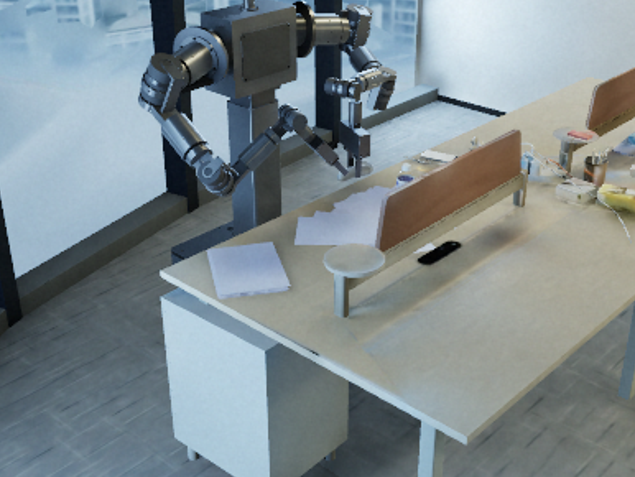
[INFO] distance camera to the whitish plastic container @ 573,194: 3.27 metres
[INFO] distance camera to the white paper sheet @ 231,267: 2.84 metres
[INFO] distance camera to point 630,204: 3.20 metres
[INFO] distance camera to point 303,219: 3.17 metres
[INFO] distance camera to point 166,157: 4.87 metres
[INFO] distance camera to point 239,293: 2.72 metres
[INFO] point 4,318 range from camera: 3.91 metres
[INFO] the whitish plastic container @ 573,194 ↔ point 278,270 distance: 1.19 metres
